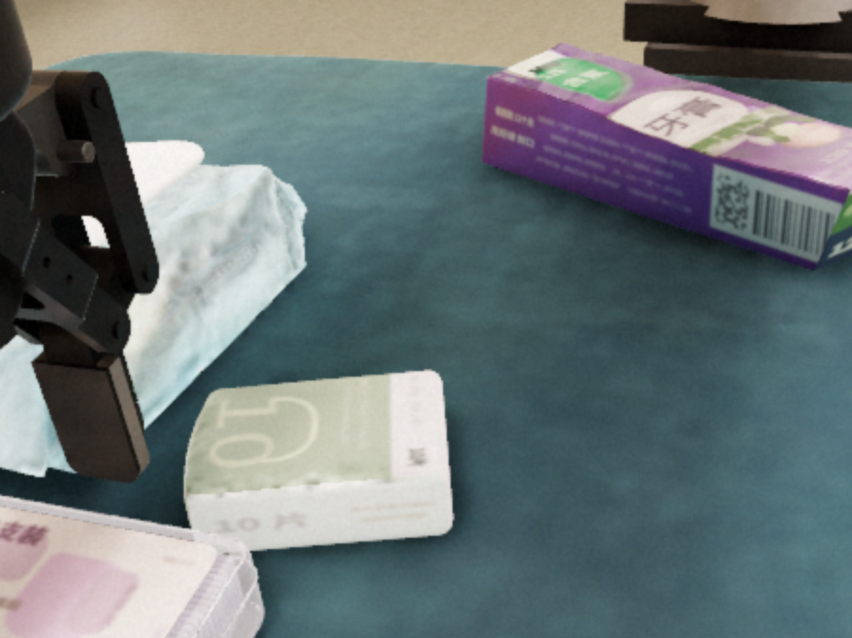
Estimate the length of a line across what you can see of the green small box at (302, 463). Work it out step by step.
True size ~ 7.2 cm
Opposite edges: (185, 473), (448, 451)
Apparent size = sqrt((448 - 185)**2 + (473 - 451)**2) = 264 px
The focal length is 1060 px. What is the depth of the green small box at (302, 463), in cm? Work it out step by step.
Depth = focal length * true size / apparent size = 1060 * 7.2 / 264 = 28.9 cm
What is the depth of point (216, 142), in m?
0.55
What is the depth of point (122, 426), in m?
0.27
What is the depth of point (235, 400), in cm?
31.4
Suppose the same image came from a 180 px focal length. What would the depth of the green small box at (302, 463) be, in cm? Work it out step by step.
Depth = focal length * true size / apparent size = 180 * 7.2 / 264 = 4.9 cm
